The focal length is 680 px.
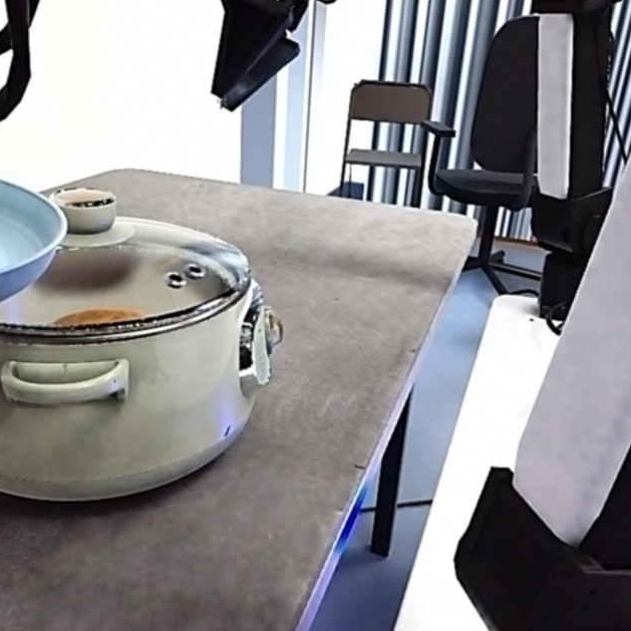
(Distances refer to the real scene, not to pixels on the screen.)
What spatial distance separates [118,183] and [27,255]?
1.052 m

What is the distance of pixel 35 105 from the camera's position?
1.188 m

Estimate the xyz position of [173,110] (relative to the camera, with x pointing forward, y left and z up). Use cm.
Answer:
(162.8, 34.1, 48.8)

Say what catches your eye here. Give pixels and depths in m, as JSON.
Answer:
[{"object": "grey green cooking pot", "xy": [84, 402], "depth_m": 0.414}]

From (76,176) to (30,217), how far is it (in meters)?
1.043

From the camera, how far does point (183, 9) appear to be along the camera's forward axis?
1591 mm

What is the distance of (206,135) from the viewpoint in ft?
5.941

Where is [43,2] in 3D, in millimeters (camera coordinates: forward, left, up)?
(1164, 465, 534)

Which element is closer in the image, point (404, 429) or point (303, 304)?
point (303, 304)

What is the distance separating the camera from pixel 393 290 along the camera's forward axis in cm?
88.8

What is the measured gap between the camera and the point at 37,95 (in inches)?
46.80

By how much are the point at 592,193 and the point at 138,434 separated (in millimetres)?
566

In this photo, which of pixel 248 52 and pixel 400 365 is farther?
pixel 400 365

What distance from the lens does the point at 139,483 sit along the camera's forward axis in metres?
0.449

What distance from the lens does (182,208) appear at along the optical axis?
119.3 centimetres

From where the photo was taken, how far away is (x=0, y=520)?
0.448 meters

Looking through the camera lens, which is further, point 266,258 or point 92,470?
point 266,258

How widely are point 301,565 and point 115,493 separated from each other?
132 millimetres
